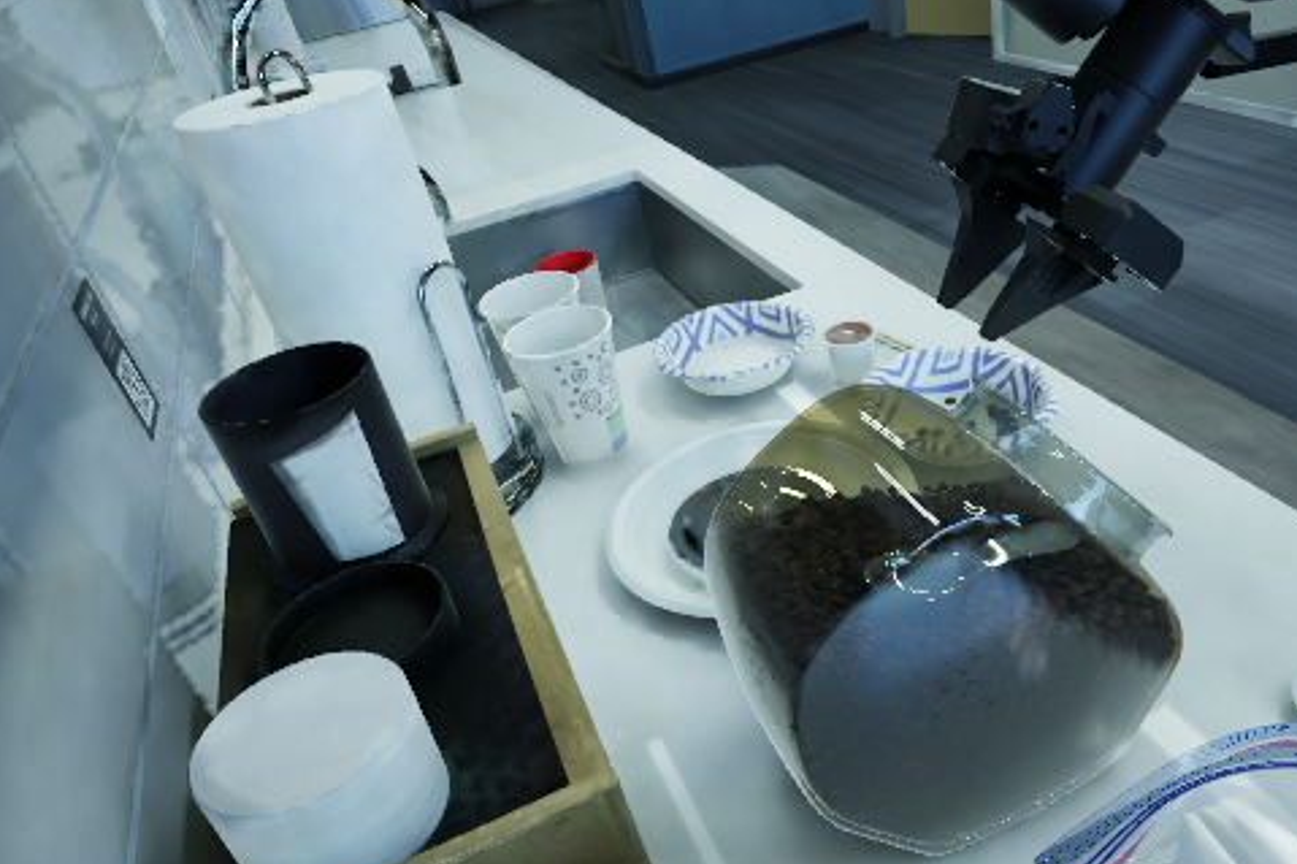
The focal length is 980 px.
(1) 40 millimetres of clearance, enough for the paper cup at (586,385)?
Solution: no
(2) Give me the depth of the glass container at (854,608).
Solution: 391 millimetres
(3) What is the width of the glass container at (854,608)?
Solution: 232 millimetres
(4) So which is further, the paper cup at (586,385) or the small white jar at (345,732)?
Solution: the paper cup
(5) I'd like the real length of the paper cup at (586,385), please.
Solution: 132 millimetres
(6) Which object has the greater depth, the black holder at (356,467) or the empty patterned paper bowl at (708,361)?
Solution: the empty patterned paper bowl
